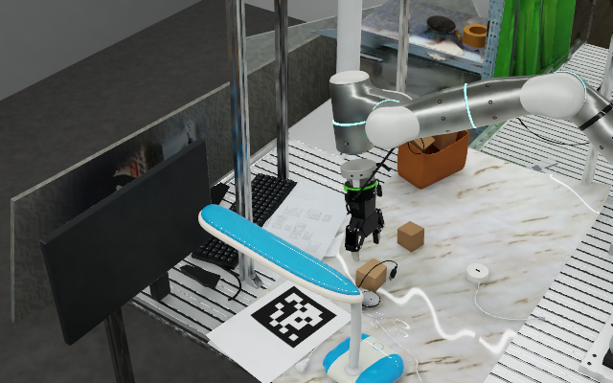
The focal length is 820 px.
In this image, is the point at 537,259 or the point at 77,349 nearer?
the point at 537,259

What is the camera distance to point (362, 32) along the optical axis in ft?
11.24

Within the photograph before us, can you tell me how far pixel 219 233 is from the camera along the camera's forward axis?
1.92m

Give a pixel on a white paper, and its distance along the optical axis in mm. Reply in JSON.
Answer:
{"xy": [293, 313], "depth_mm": 2118}

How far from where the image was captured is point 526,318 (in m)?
2.10

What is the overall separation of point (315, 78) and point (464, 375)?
2011mm

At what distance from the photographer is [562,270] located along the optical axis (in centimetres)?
225.8

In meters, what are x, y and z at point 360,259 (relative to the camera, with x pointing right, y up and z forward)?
(0.150, -0.190, 2.290)

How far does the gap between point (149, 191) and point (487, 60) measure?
1.72m

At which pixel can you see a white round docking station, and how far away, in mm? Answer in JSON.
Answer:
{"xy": [472, 274], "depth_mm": 2207}

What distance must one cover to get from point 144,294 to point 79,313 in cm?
31.6

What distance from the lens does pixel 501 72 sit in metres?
3.18

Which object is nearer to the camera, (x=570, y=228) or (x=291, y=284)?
(x=291, y=284)

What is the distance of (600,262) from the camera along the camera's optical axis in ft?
7.49

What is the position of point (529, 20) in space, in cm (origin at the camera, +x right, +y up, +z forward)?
(83.6, 64.2, 309.4)

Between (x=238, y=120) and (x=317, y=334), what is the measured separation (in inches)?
22.51

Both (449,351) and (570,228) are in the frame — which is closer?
(449,351)

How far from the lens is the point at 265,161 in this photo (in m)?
2.69

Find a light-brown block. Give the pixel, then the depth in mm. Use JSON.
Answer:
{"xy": [409, 240], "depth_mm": 2296}

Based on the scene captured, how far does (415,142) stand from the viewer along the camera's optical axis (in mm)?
2496
